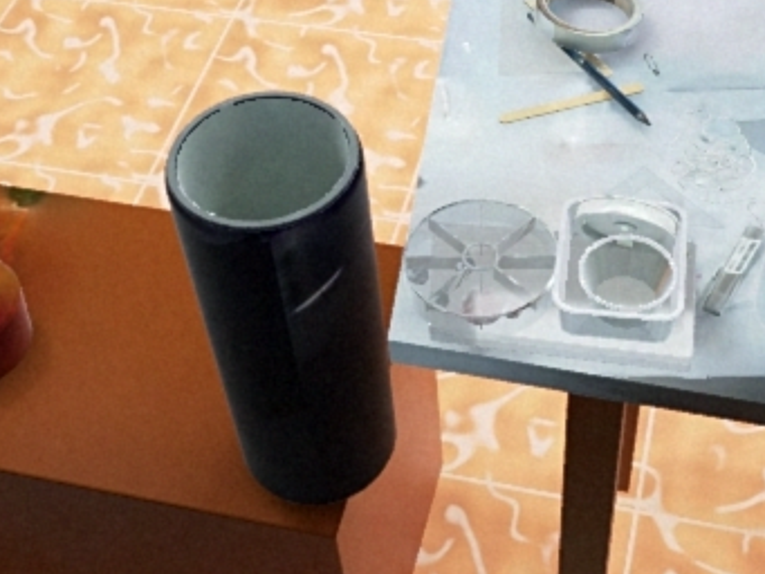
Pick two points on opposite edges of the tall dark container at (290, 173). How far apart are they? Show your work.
Physical span ≈ 13.7 cm
Edges: (204, 322), (379, 272)
Span in pixels = √((379 − 204)² + (322 − 272)²) = 182 px
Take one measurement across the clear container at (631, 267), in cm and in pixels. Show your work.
Physical span ≈ 6.0 cm
Edges: (579, 274), (677, 274)
Span in pixels = 677 − 579 = 98 px
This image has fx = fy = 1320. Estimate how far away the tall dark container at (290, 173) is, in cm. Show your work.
Depth = focal length × physical span ÷ span in pixels = 1320 × 13.7 ÷ 182 = 99.4 cm
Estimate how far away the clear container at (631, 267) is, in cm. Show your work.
Depth = focal length × physical span ÷ span in pixels = 1320 × 6.0 ÷ 98 = 80.8 cm
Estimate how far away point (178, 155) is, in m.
0.928
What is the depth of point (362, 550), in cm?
124.7
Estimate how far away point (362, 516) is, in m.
1.225
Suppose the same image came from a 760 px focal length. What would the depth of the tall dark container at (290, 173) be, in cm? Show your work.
Depth = focal length × physical span ÷ span in pixels = 760 × 13.7 ÷ 182 = 57.2 cm
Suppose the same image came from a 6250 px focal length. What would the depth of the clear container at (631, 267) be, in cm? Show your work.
Depth = focal length × physical span ÷ span in pixels = 6250 × 6.0 ÷ 98 = 382.7 cm
